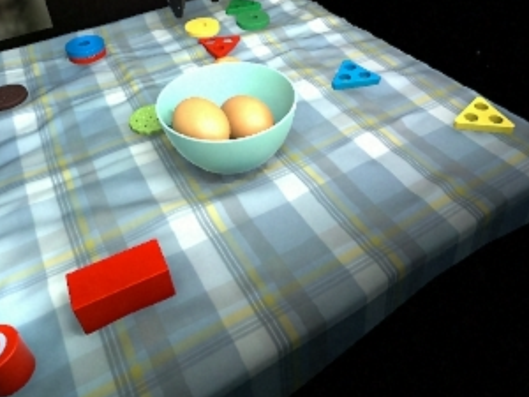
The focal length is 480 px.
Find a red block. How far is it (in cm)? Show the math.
Location: (136, 288)
Edge pixels: (107, 257), (130, 313)
Size in pixels = sqrt((130 - 107)^2 + (313 - 257)^2) = 61 px
Actual size: about 3.8 cm
Distance = focal length * actual size / size in pixels = 480 * 3.8 / 61 = 29.9 cm
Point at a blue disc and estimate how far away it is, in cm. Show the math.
Location: (80, 50)
Edge pixels: (65, 46), (104, 46)
Size in pixels = 104 - 65 = 39 px
Actual size: about 4.6 cm
Distance = focal length * actual size / size in pixels = 480 * 4.6 / 39 = 56.6 cm
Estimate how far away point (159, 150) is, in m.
0.443
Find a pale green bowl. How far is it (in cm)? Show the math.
Location: (249, 83)
Edge pixels: (173, 144), (292, 84)
Size in pixels = sqrt((292 - 173)^2 + (144 - 84)^2) = 133 px
Actual size: about 11.7 cm
Distance = focal length * actual size / size in pixels = 480 * 11.7 / 133 = 42.2 cm
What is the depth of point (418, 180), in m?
0.400
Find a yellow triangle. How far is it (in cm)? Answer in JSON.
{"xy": [484, 112], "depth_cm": 45.7}
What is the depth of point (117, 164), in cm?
42.9
